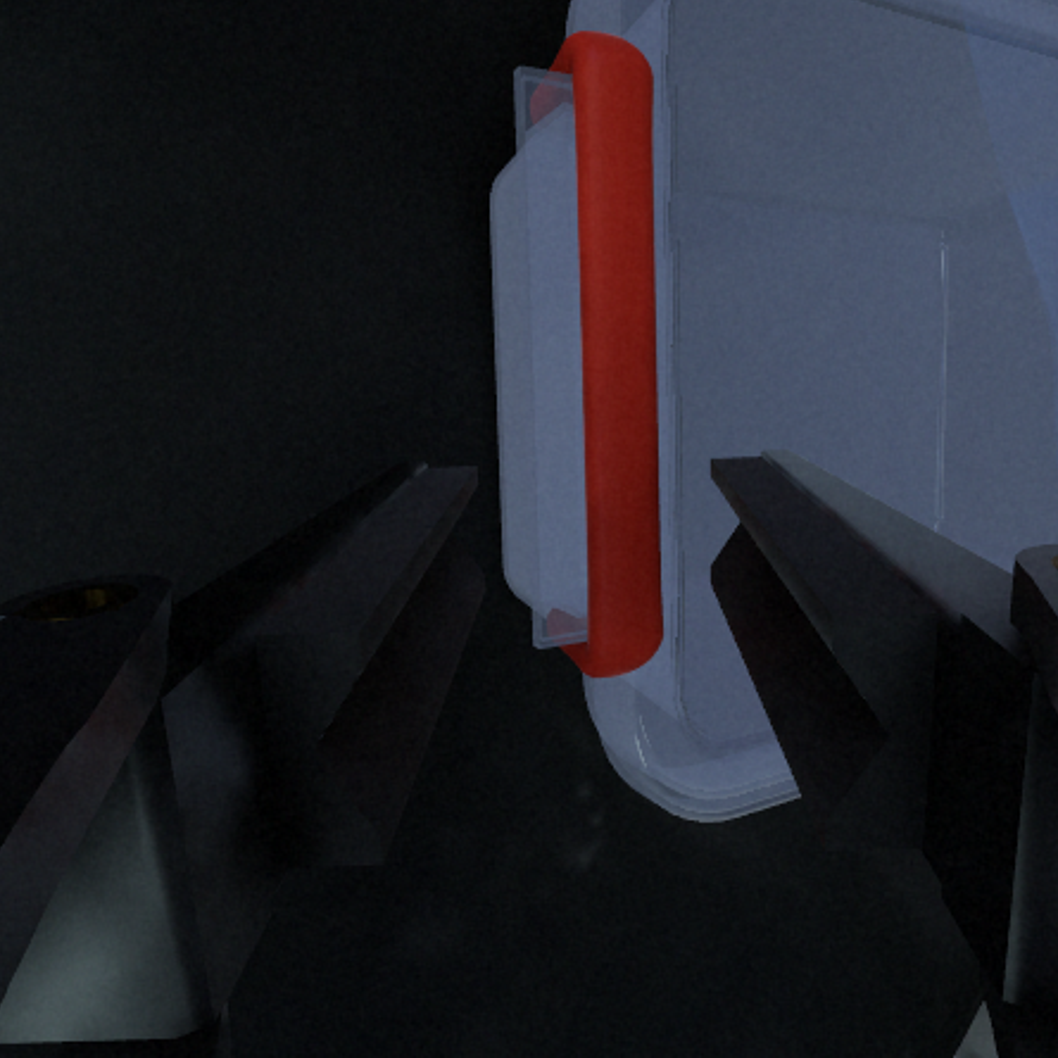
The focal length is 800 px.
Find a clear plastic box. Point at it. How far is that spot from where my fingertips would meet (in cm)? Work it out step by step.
Where the fingertips would meet: pixel (595, 524), depth: about 11.9 cm
Clear plastic box: pixel (616, 597), depth: about 10.9 cm
Ahead = object depth - fingertip depth = 10.9 - 11.9 = -1.0 cm
Right of the fingertips: about 0.3 cm
Down from the fingertips: about 1.0 cm
Straight-line distance = sqrt(ahead^2 + right^2 + down^2) = sqrt((-1.0)^2 + 0.3^2 + 1.0^2) = 1.4 cm
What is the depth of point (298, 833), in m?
0.061
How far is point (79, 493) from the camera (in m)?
0.165
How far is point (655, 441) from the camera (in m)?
0.110
